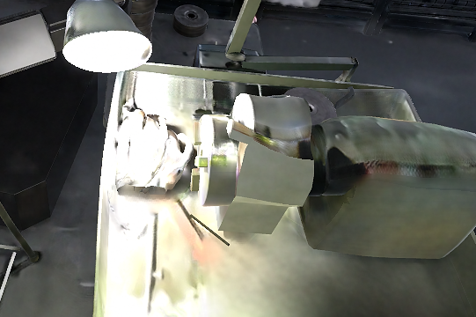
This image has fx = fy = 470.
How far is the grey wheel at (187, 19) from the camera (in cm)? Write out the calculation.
Physical size ≈ 9.7 cm
Edge pixels: (173, 17), (207, 24)
Apparent size = sqrt((207 - 173)^2 + (24 - 17)^2) = 35 px
Distance = focal length * physical size / apparent size = 470 * 9.7 / 35 = 130.3 cm
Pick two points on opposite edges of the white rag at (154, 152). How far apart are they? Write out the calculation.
Physical size ≈ 13.3 cm
Edge pixels: (151, 194), (158, 115)
Apparent size = sqrt((158 - 151)^2 + (194 - 115)^2) = 79 px
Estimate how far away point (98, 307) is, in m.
0.57
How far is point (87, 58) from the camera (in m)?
0.68
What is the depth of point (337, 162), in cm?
59.0
